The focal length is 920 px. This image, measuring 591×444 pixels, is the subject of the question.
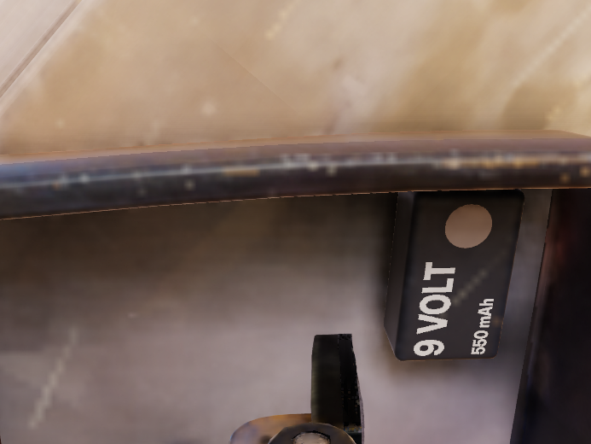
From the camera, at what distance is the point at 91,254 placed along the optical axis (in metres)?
0.218

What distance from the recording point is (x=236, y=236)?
221 mm

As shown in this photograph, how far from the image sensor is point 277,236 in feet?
0.730

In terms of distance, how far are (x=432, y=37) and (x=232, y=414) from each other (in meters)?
0.110

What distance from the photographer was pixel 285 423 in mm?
138

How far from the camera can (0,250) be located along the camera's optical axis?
215 millimetres

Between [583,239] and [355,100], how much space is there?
0.065 meters

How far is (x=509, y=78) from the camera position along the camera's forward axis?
21.4 centimetres

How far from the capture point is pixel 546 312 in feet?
0.790

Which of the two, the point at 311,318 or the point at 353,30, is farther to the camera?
the point at 311,318

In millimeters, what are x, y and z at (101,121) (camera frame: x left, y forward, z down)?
(43, 207, -22)

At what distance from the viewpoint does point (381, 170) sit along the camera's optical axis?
0.538 ft

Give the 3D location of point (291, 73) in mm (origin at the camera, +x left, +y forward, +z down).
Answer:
(1, 207, -33)

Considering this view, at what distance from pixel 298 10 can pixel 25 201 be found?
3.00 inches

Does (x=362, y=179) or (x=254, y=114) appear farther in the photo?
(x=254, y=114)

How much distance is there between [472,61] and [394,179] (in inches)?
2.33

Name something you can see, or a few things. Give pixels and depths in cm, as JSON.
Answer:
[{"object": "block battery", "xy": [455, 296], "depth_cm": 21.5}]

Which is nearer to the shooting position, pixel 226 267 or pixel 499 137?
pixel 499 137
